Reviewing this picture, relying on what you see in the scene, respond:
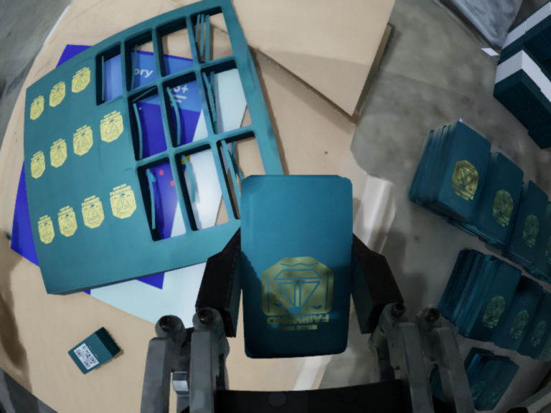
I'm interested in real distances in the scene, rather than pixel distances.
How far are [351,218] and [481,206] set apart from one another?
0.204 meters

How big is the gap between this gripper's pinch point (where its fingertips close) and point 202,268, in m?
0.175

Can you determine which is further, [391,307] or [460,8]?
[460,8]

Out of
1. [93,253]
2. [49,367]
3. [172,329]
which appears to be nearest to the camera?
[172,329]

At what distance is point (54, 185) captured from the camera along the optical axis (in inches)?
10.40

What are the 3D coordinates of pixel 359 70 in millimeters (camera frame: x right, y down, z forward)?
(89, -145, 252)

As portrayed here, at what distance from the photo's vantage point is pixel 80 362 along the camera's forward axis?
0.263m

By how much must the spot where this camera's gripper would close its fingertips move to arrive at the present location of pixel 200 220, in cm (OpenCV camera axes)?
(-9.1, 0.3, 14.0)

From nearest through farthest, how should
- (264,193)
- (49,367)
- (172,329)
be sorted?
(172,329) → (264,193) → (49,367)

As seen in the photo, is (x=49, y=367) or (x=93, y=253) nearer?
(x=93, y=253)

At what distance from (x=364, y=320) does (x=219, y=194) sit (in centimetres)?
21.9

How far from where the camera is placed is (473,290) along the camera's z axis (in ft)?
0.752

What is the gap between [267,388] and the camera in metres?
0.284

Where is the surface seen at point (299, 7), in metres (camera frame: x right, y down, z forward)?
(0.030, -0.245, 0.267)

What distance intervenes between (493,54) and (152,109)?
52.4 cm

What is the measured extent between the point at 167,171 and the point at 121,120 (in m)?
0.084

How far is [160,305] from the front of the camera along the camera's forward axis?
0.283m

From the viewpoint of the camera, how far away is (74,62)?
0.266 m

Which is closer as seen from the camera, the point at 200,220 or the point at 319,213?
the point at 319,213

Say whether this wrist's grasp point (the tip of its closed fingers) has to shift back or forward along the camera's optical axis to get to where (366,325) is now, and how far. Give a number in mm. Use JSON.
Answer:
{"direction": "back", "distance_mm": 50}

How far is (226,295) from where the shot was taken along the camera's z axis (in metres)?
0.092

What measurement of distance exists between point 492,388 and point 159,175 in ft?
1.847

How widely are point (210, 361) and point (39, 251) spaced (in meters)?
0.367

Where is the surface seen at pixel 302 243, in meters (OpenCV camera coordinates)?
(0.012, 0.017, 0.119)

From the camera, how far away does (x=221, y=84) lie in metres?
0.285

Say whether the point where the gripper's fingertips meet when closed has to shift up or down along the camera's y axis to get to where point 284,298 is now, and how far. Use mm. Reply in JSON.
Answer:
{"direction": "down", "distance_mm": 30}

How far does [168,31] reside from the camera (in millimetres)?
282
